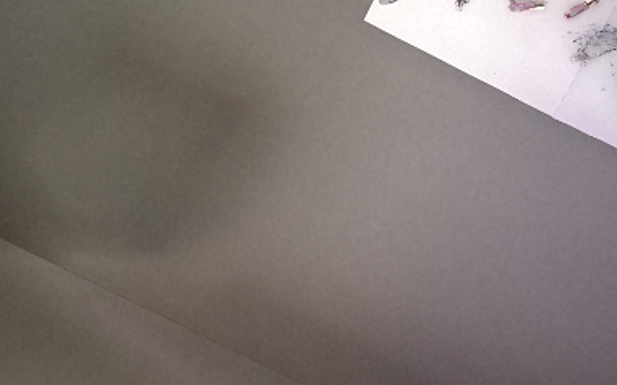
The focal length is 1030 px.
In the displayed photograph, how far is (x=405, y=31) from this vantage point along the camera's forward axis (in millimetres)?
2945

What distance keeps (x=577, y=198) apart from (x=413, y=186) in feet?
1.887

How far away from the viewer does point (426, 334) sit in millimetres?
3829

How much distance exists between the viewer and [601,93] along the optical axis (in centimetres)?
289.3

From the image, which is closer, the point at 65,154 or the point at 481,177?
the point at 481,177

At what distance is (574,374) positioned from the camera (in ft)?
12.336

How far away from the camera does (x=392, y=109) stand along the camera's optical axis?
12.196 feet

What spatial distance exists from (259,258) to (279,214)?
0.186 m

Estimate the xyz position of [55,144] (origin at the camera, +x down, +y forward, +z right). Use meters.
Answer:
(-0.184, 3.957, -0.972)

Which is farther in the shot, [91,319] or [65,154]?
[65,154]

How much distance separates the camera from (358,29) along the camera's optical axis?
3.693 m

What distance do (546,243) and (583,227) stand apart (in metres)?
0.141

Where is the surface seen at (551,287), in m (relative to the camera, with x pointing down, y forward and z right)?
(0.339, 3.724, 0.870)

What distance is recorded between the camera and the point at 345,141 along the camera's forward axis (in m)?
3.765

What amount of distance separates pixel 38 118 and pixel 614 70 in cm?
217.6

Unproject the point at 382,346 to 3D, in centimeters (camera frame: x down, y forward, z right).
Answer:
(57.6, 386.5, 27.7)

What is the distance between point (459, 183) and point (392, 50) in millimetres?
532

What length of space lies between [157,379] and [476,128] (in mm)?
1412

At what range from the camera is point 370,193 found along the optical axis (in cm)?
378.0

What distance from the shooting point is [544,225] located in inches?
145.37
